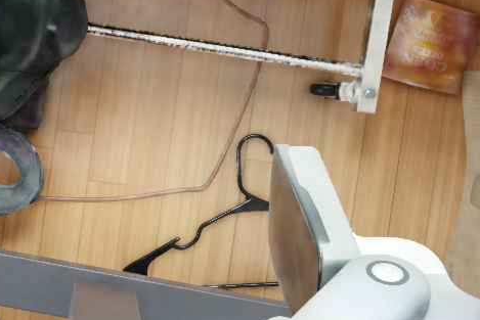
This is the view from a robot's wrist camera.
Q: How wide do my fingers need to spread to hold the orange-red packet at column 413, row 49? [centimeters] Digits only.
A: 12.0
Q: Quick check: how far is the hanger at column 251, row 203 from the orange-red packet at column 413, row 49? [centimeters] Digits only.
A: 32.8
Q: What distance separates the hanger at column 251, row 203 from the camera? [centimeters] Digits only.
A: 137.4
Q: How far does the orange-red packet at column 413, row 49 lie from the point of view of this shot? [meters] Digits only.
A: 1.349
